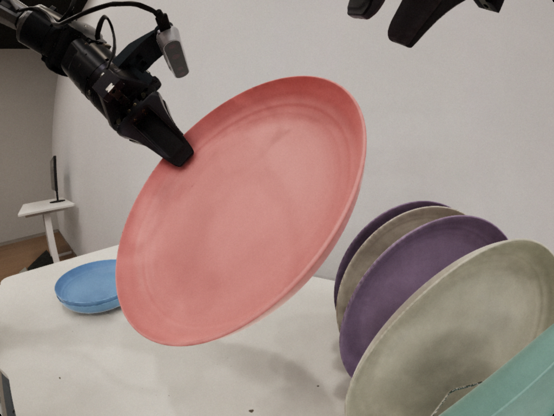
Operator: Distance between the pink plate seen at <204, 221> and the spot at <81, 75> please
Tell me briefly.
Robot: approx 21.2 cm
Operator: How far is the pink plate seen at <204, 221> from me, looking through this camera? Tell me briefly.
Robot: I'd estimate 15.9 cm.
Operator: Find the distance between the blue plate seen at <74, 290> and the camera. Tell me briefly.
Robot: It's roughly 34.4 cm from the lens.
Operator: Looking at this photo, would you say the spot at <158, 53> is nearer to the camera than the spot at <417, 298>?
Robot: no
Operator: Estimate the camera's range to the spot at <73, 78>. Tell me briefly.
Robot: 16.4 cm from the camera.
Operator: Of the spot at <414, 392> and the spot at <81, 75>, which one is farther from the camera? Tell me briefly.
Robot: The spot at <81, 75>, I'd say.
